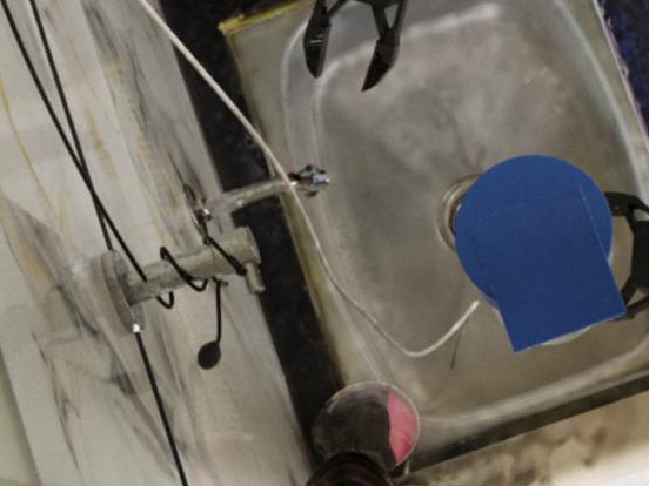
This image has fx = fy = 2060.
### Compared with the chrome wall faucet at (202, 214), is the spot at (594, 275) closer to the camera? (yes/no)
yes

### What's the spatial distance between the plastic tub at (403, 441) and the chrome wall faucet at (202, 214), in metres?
0.40m

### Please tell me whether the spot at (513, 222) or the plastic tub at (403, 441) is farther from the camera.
the plastic tub at (403, 441)

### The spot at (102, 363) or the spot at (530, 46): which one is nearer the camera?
the spot at (102, 363)

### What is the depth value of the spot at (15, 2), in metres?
1.74m

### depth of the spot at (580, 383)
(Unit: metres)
2.52m

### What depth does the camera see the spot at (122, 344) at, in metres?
1.67m

